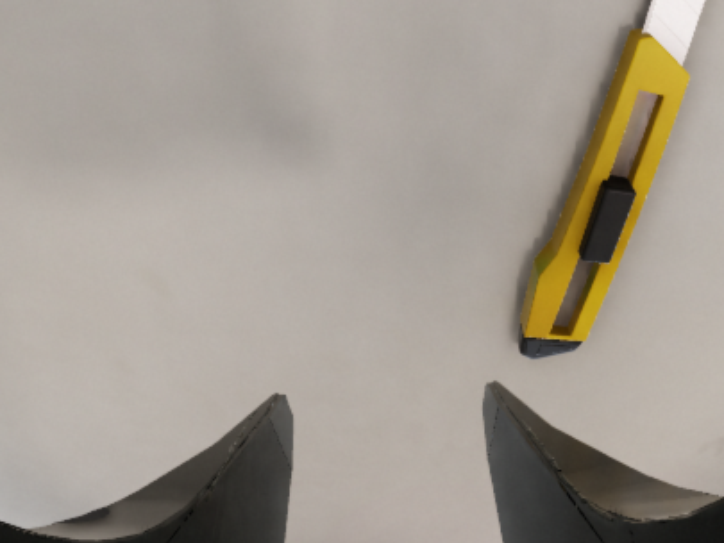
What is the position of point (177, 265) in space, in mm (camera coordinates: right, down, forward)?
(-77, -4, 259)

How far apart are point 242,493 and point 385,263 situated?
161 mm

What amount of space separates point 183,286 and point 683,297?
0.222 meters

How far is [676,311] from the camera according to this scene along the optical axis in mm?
267

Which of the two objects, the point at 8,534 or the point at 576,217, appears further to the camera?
the point at 576,217

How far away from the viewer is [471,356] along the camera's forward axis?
0.290m

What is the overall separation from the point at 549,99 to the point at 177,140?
0.431ft

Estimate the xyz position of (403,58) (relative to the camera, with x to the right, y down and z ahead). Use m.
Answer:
(0.013, -0.071, 0.201)

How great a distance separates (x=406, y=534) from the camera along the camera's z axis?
1.326ft

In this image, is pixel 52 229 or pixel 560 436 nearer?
pixel 560 436

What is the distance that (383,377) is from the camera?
0.986ft

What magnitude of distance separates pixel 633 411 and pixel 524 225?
14.4cm

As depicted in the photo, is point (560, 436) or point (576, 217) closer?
point (560, 436)

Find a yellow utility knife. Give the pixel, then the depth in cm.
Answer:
(631, 97), 19.3 cm

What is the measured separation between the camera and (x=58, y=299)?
271mm

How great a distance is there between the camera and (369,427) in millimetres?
326

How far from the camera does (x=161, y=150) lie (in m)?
0.224

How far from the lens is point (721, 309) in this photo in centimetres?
26.5
